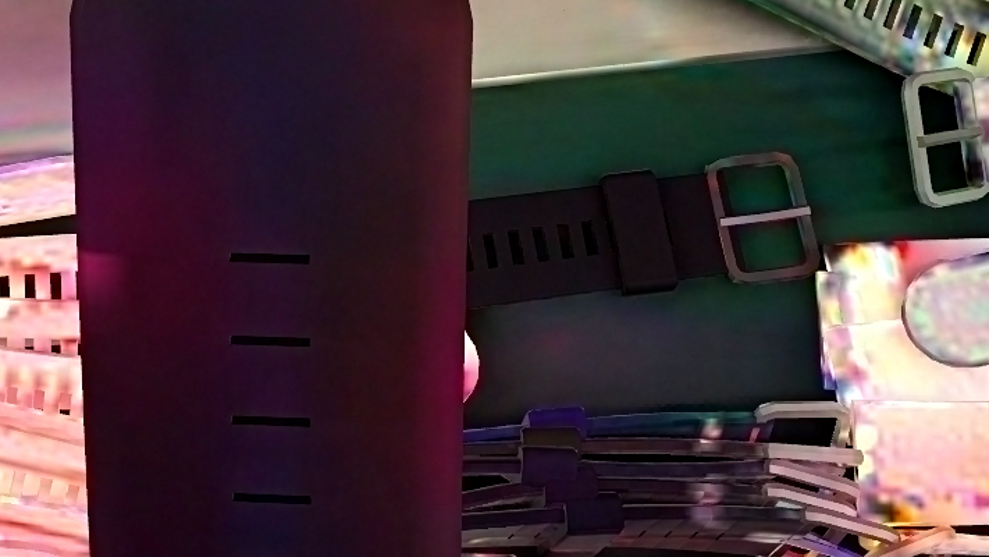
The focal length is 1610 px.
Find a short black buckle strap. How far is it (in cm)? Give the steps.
Pixel: (668, 213)
Endpoints: (470, 253), (810, 212)
Span in the image = sqrt((810 - 470)^2 + (253 - 212)^2) = 342 px
True span ≈ 6.6 cm
Distance = focal length * true span / span in the image = 1610 * 6.6 / 342 = 31.1 cm
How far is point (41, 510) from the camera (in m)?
0.27
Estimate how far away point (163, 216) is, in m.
0.08
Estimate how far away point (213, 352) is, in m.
0.08
